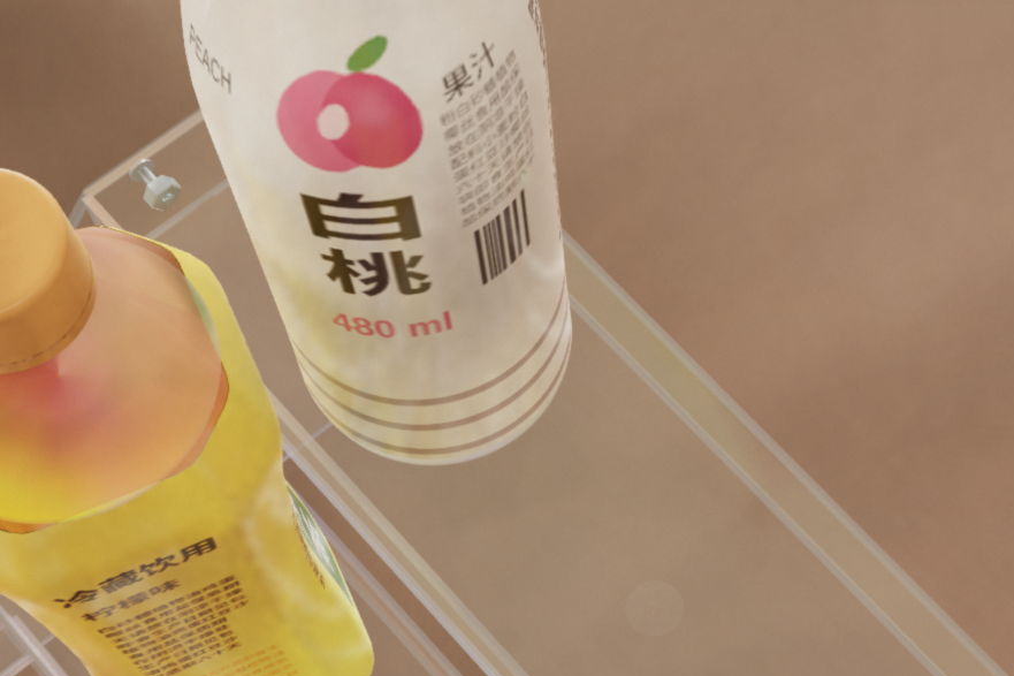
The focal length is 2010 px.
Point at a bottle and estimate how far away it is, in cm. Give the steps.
Pixel: (427, 316)
Edges: (251, 238), (559, 209)
Apparent span = √((559 - 251)² + (238 - 209)²) = 309 px
Actual span ≈ 5.8 cm
Depth = focal length × actual span / apparent span = 2010 × 5.8 / 309 = 37.7 cm
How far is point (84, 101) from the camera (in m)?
0.670
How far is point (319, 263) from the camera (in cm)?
36.3
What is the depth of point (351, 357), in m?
0.399
